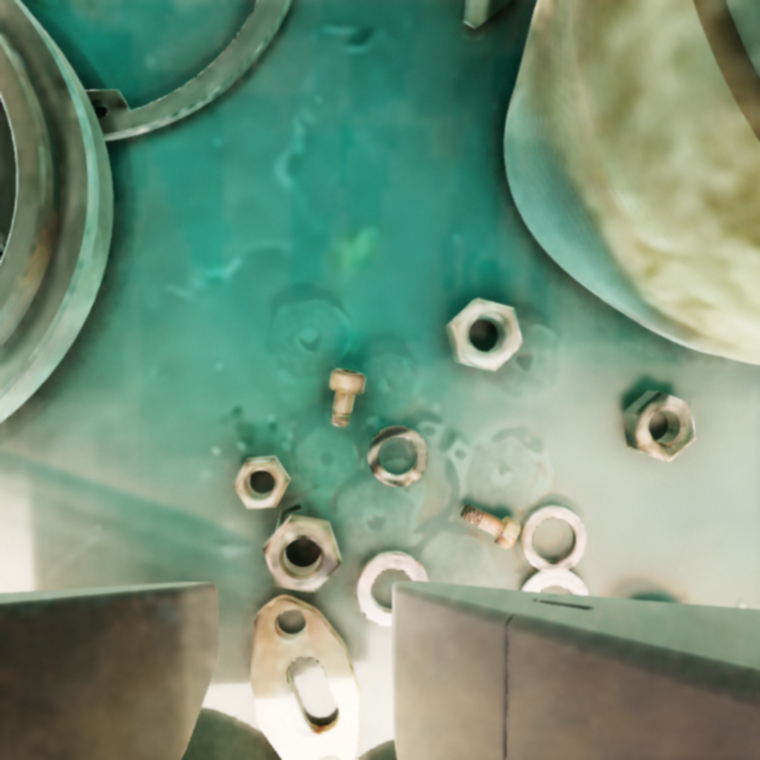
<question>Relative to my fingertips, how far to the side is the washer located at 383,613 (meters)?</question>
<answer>right 0.010</answer>
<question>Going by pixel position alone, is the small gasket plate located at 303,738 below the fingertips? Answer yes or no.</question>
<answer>Yes</answer>
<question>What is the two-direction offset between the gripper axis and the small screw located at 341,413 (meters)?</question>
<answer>right 0.003; up 0.022</answer>
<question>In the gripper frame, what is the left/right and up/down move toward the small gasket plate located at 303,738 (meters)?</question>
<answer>left 0.004; down 0.038</answer>
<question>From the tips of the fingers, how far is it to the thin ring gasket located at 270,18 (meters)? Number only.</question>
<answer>0.102</answer>
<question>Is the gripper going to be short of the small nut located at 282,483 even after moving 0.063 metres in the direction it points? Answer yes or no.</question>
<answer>No</answer>
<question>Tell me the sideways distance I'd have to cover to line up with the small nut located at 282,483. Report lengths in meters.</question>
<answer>left 0.008</answer>
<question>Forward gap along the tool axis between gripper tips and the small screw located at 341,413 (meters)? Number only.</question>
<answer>0.034</answer>
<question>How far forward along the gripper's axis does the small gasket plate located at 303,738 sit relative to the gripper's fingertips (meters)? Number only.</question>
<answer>0.030</answer>
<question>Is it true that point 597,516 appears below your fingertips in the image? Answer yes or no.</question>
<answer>No</answer>
